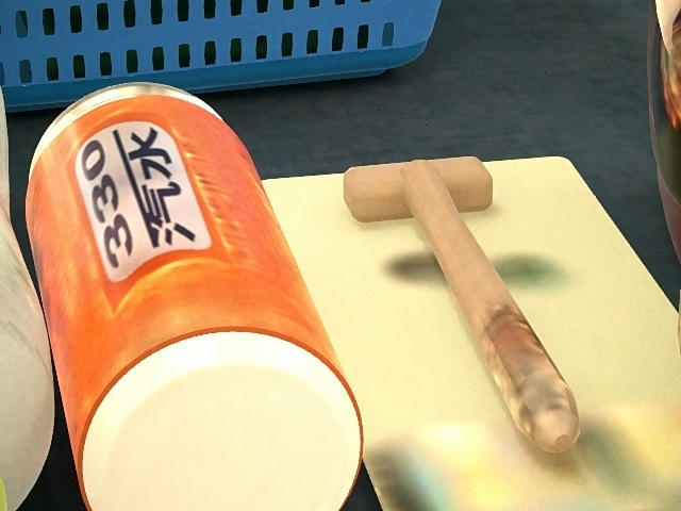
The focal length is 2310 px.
How far into the scene is the orange cylinder at (139, 208), counting from the camera? In millimetres, please.
=> ~483 millimeters.
For this image, determine the depth of the surface at (497, 212). In millimetres, please.
=> ~608 millimeters.
What's the depth to the surface at (441, 472)? In millimetres, please.
=> ~490 millimeters.
how far is the surface at (166, 362) from the surface at (503, 373) in real life
In millimetres, please.
=> ~101 millimeters.
What distance separates the surface at (497, 212) from the orange cylinder at (139, 208)? In millimetres, please.
=> ~150 millimeters.
